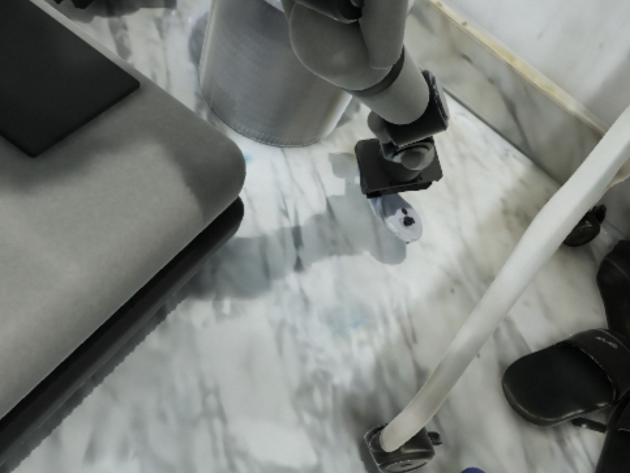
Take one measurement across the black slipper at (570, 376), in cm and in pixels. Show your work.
Real span ≈ 10.9 cm
Edges: (557, 342), (585, 415)
Span in pixels = √((585 − 557)² + (415 − 342)²) = 78 px
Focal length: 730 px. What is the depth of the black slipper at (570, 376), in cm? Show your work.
Depth = focal length × real span / span in pixels = 730 × 10.9 / 78 = 102.0 cm
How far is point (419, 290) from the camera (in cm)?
100.5
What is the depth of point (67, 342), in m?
0.607
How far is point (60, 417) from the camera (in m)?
0.740
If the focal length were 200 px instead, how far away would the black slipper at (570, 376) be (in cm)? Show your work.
Depth = focal length × real span / span in pixels = 200 × 10.9 / 78 = 27.9 cm
